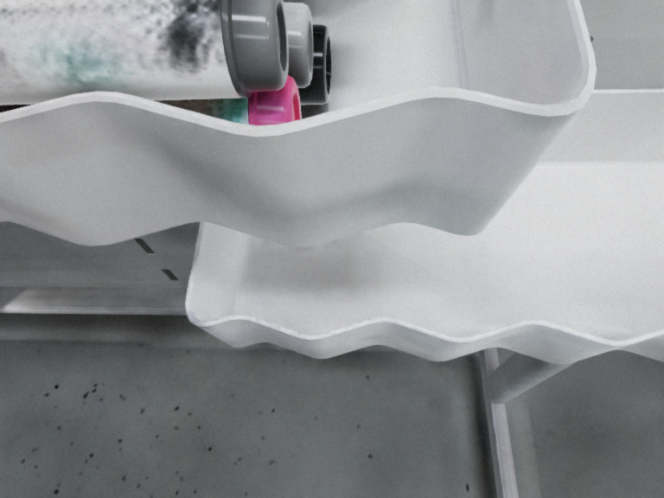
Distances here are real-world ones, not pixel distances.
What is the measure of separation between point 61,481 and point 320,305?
72.2cm

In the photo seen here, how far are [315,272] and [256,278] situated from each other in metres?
0.023

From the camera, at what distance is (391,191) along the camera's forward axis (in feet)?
0.237

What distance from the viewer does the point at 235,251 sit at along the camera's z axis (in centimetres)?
16.8

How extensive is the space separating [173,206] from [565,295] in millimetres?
141

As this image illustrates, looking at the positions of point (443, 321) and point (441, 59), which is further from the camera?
point (443, 321)

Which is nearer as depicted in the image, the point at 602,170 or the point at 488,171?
the point at 488,171

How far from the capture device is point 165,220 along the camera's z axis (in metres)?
0.085

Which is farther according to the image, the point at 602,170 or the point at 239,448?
the point at 239,448

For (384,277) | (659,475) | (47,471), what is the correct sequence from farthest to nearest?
(47,471) > (659,475) > (384,277)

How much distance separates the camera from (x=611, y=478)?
62.5 centimetres

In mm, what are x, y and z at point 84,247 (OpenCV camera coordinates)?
(-152, -1, 275)

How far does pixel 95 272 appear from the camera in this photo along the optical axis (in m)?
0.309

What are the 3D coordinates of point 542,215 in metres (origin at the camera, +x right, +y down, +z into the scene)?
(0.083, -0.013, 0.176)

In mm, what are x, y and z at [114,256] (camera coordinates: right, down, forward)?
(-138, 5, 285)

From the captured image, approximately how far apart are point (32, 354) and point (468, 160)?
2.965ft

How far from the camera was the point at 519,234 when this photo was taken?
0.568 feet

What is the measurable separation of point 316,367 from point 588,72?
708 mm

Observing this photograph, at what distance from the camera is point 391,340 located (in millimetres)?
145

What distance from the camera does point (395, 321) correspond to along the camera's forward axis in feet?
0.402

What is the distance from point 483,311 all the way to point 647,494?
2.187ft

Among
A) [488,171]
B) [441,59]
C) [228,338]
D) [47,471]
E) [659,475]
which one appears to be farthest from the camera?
[47,471]

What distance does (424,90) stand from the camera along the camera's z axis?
5.1 centimetres
